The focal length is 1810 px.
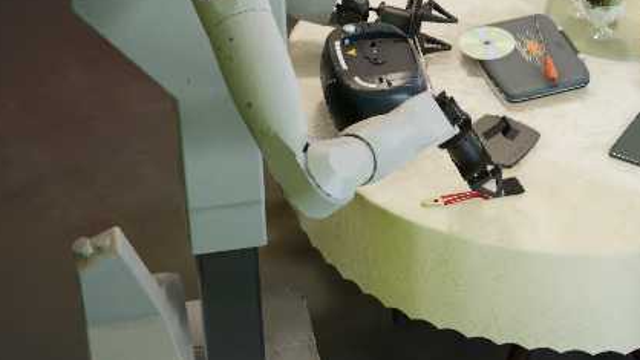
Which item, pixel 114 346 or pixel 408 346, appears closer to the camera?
pixel 114 346

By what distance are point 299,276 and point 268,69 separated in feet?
5.517

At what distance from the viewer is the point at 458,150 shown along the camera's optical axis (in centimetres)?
335.0

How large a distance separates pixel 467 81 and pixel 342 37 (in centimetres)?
30.0

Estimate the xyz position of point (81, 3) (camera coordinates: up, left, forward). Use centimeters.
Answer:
(31.1, 42.0, 322.5)

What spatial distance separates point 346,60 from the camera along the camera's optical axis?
3.633 meters

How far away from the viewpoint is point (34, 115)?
16.865 ft

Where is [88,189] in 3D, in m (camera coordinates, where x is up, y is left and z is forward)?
(-0.025, 0.620, 4.871)

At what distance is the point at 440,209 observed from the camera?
11.299ft

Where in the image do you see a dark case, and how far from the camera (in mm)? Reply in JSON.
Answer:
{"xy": [519, 78], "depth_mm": 3725}

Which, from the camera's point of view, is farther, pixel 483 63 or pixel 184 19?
pixel 483 63

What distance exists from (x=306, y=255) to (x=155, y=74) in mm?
1373

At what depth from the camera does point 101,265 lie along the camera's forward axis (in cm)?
365.9

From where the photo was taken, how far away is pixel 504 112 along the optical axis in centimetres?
369.2

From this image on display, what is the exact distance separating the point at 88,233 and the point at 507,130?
167.2cm

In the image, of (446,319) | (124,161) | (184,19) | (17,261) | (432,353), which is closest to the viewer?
(184,19)

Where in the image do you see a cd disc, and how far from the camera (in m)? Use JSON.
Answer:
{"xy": [498, 37], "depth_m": 3.842}

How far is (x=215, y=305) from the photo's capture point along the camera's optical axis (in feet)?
12.315

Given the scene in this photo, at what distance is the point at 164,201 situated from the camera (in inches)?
189.79
